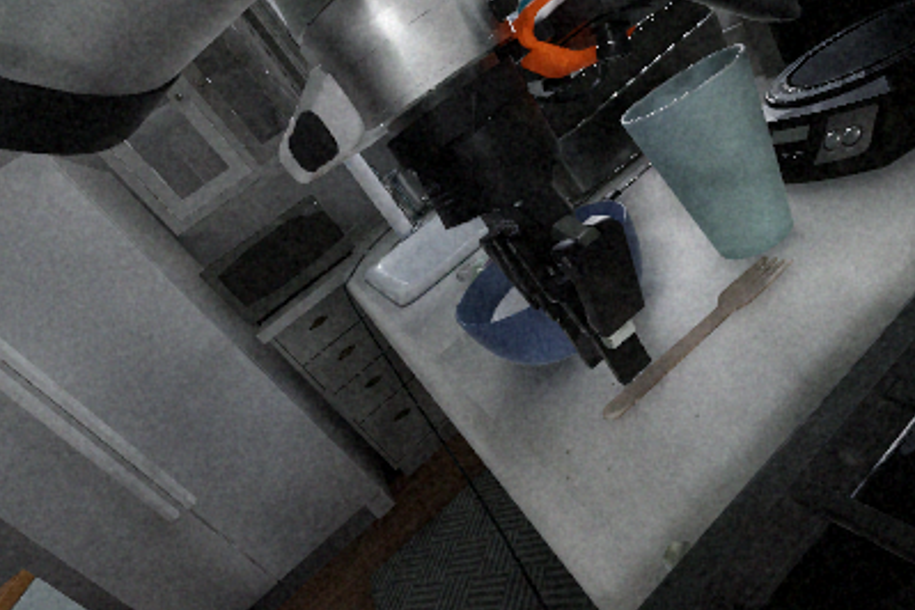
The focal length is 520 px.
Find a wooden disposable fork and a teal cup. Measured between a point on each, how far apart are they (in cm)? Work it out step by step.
Wooden disposable fork: at (764, 274), depth ~ 34.3 cm
Teal cup: at (709, 104), depth ~ 31.2 cm
Offset across the image ~ 11.2 cm
Depth offset = 34.3 - 31.2 = 3.1 cm
Straight-line distance = sqrt(offset across the image**2 + depth offset**2) = sqrt(11.2**2 + 3.1**2) = 11.6 cm
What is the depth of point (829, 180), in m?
0.396
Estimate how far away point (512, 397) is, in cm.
41.6
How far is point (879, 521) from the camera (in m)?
0.154
